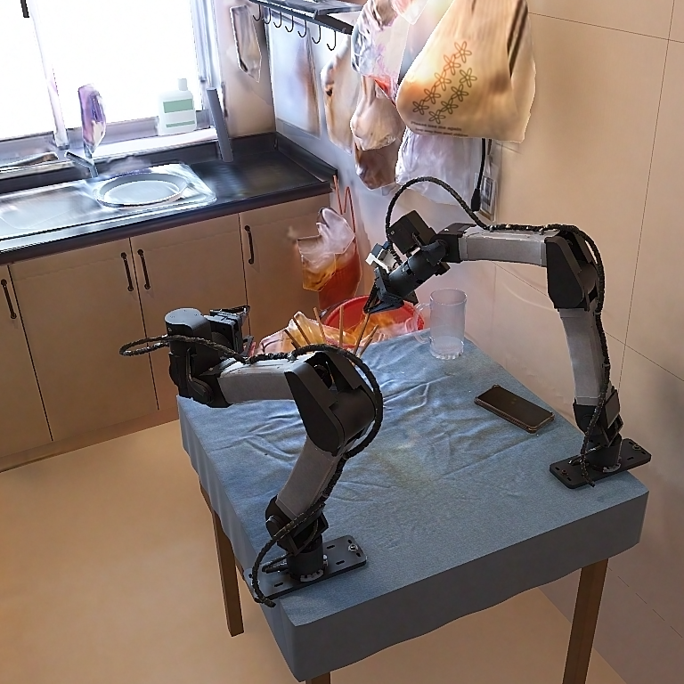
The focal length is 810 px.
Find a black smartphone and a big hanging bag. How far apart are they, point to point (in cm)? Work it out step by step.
Black smartphone: at (512, 409), depth ~ 171.9 cm
Big hanging bag: at (461, 74), depth ~ 172.9 cm
Offset across the image ~ 72.3 cm
Depth offset = 172.9 - 171.9 = 1.0 cm
Straight-line distance = sqrt(offset across the image**2 + depth offset**2) = sqrt(72.3**2 + 1.0**2) = 72.3 cm
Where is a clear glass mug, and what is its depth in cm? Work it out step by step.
Location: (448, 316)
Edges: (435, 357), (441, 288)
Size in the image = sqrt((441 - 435)**2 + (357 - 288)**2) = 69 px
Physical size ~ 16.4 cm
Distance from the camera = focal length * physical size / size in the image = 810 * 16.4 / 69 = 192.5 cm
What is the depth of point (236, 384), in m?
1.217
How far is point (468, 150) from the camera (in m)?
1.985
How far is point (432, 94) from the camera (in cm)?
176.1
